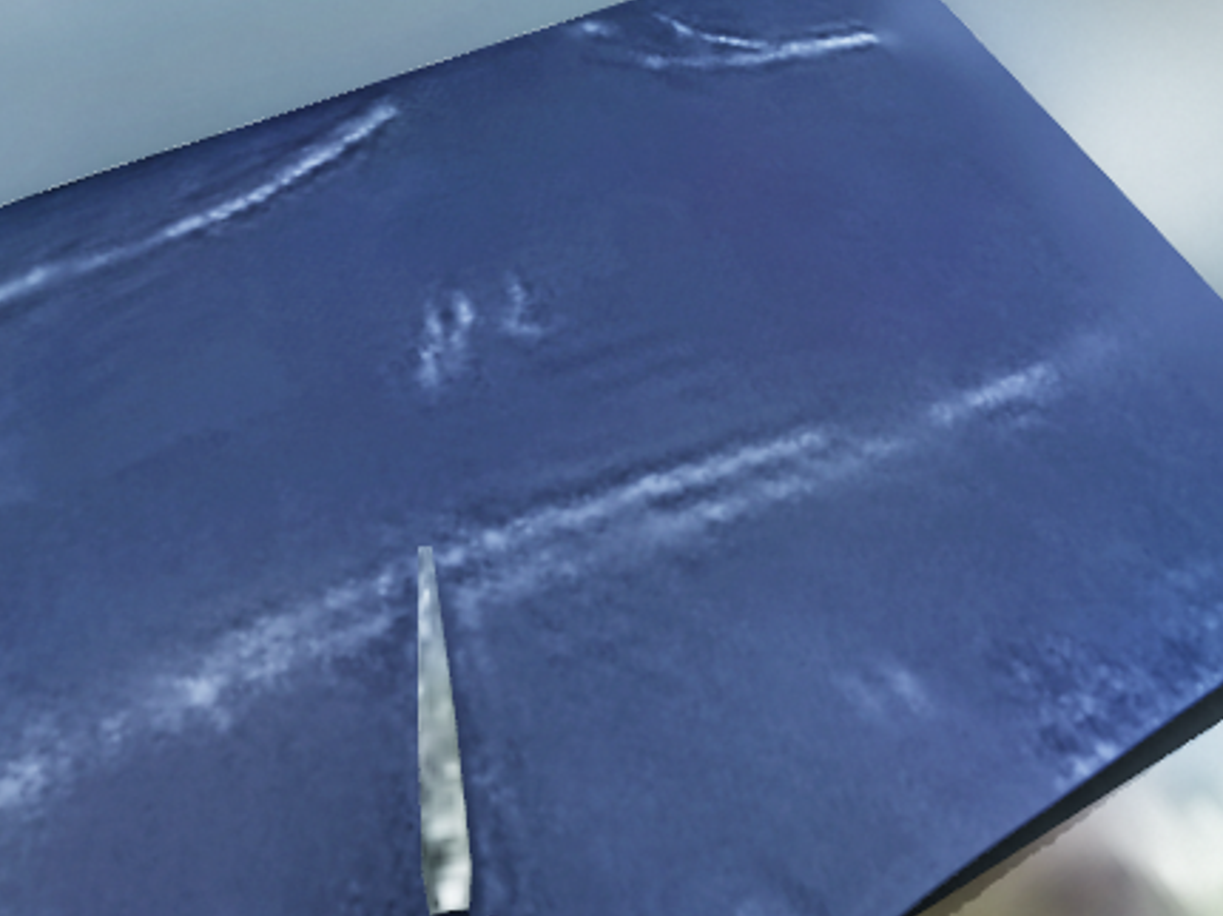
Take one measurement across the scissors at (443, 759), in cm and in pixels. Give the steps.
Real size: about 15.4 cm
Edges: (439, 603), (447, 912)
Size in pixels = sqrt((447 - 439)^2 + (912 - 603)^2) = 309 px
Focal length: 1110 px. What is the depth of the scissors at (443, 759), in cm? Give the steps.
Distance from the camera = focal length * real size / size in pixels = 1110 * 15.4 / 309 = 55.3 cm
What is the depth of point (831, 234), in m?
0.71
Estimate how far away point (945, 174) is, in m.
0.74
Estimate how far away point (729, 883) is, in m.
0.53
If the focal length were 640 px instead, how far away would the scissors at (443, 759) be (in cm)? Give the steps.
Distance from the camera = focal length * real size / size in pixels = 640 * 15.4 / 309 = 31.9 cm
